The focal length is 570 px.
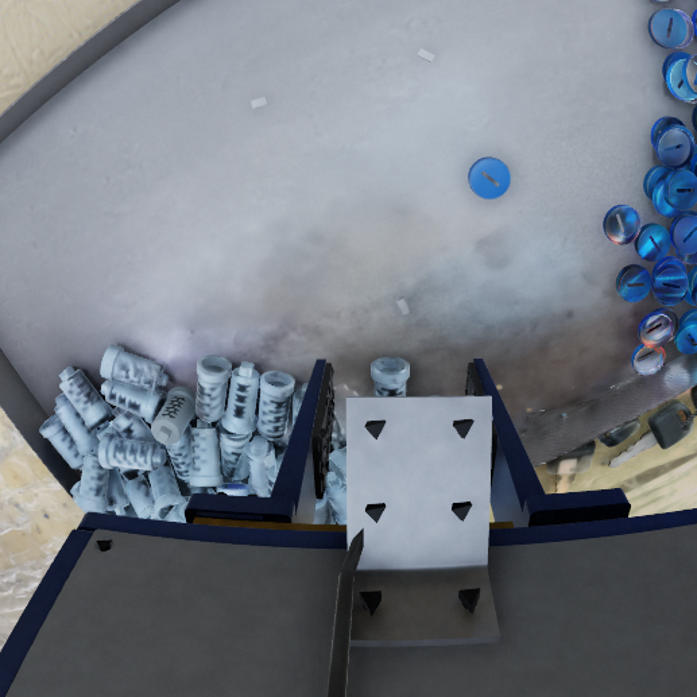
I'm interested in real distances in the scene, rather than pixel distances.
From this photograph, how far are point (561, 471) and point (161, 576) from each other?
0.233m

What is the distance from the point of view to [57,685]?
0.256 feet

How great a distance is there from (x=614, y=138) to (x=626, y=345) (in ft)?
0.327

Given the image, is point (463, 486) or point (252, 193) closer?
point (463, 486)

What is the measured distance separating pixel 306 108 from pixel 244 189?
0.043 metres

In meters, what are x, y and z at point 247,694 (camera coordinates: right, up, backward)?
(-0.017, -0.057, -0.081)

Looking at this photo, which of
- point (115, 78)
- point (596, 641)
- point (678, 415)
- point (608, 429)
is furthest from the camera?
point (678, 415)

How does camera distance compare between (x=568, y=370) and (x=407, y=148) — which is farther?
(x=568, y=370)

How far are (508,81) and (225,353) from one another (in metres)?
0.176

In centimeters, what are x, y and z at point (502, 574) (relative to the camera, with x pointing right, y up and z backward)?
(3.0, -4.5, -10.4)

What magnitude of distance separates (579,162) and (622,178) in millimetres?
22

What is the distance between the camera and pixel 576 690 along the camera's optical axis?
7.7 cm

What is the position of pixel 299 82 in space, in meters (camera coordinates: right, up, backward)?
(-0.021, 0.107, -0.212)

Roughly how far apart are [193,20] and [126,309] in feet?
0.448

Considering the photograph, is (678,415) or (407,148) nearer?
(407,148)

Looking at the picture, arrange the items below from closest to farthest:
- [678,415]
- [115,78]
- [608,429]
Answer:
[115,78] → [608,429] → [678,415]

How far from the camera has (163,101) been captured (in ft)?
0.713

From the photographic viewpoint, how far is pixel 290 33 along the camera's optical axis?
0.666 ft

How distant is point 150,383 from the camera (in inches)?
10.22

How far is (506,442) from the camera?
0.525 feet

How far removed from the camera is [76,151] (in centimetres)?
22.8

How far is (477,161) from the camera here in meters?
0.218

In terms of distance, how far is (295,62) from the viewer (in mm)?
208
